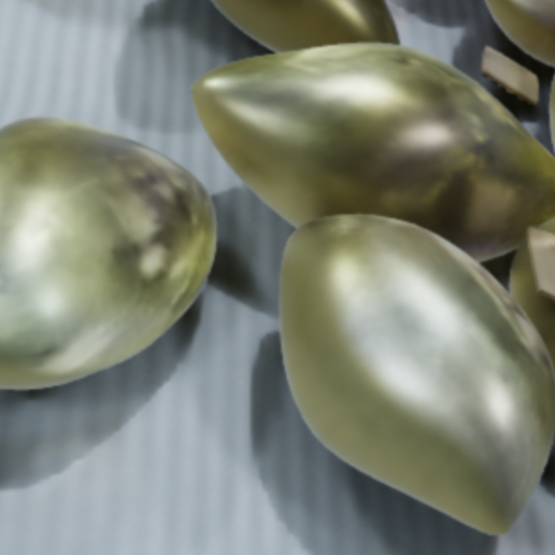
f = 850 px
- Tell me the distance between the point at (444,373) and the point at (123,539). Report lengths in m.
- about 0.08 m
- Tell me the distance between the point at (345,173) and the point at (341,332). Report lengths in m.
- about 0.05 m
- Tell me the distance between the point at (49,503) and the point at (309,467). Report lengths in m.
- about 0.06 m
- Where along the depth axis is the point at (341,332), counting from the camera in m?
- about 0.17 m
